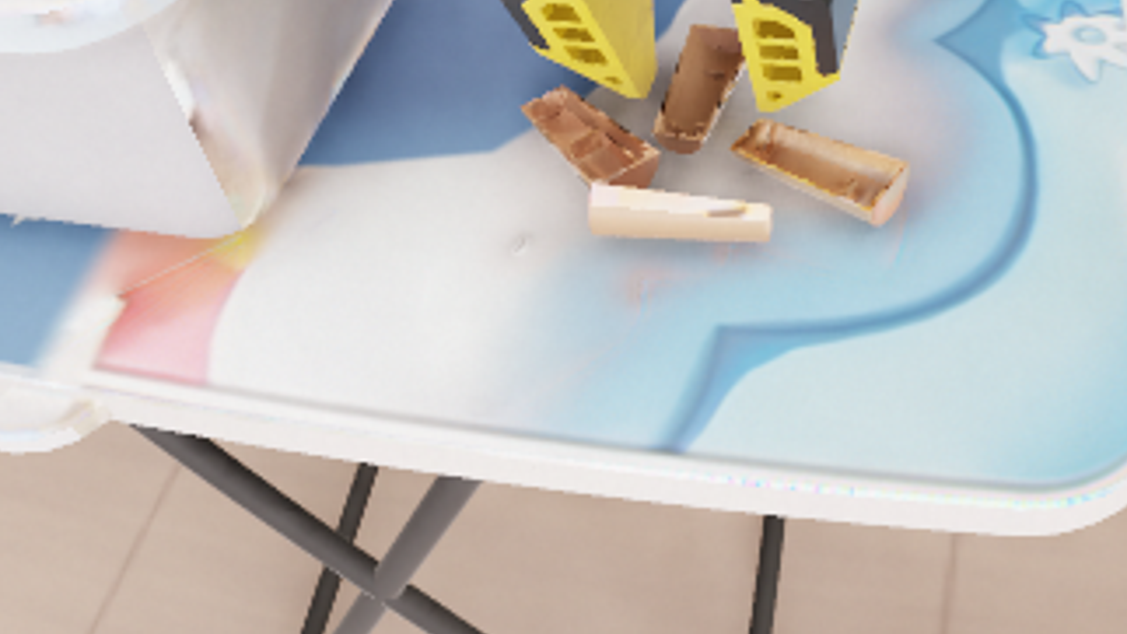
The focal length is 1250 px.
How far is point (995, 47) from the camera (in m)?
0.359
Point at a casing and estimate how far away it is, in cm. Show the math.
Pixel: (708, 215)
Opposite edges: (588, 207), (773, 230)
Size in the image = √((773 − 588)² + (230 − 207)²) = 186 px
Actual size ≈ 4.9 cm
Distance from the camera = focal length × actual size ÷ size in the image = 1250 × 4.9 ÷ 186 = 32.9 cm
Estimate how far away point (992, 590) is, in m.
0.755
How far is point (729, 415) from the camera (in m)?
0.288
